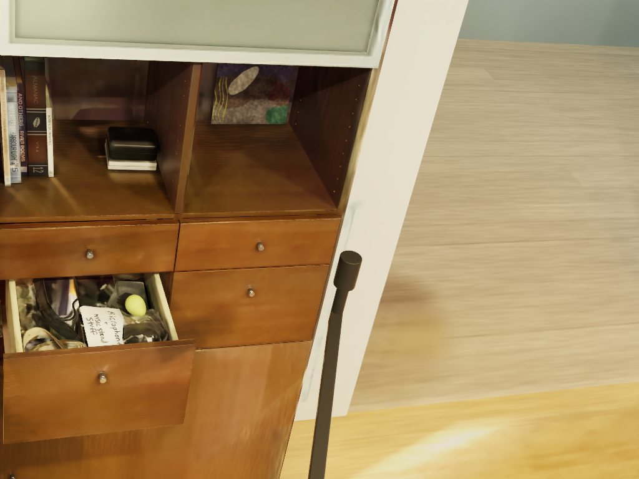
Input: Figure out whether pixel column 43, row 461 or the open drawer near column 106, row 378 is nearer the camera.
Output: The open drawer near column 106, row 378 is closest.
Input: Find the distance between pixel column 39, row 427 and the camera. (in m) Roughly is fine.
Output: 1.8 m or so.
Input: Are the camera and pixel column 188, row 353 separated by more than 4 m? (yes/no)
Output: No
Input: Using depth, how far is the black box near column 130, row 149 from the open drawer near column 106, row 378 (m)? Roughly is fine.
Output: The distance is about 0.5 m.
Input: the depth at the black box near column 130, row 149 (m)? Roughly is fine.
Output: Estimated at 2.0 m.
Input: How far is pixel column 226, row 47 from pixel column 43, row 461 (m)? Roughly is fine.
Output: approx 1.1 m
Input: how about pixel column 226, row 47, is it farther than 3 m from the camera
(yes/no)
Output: No
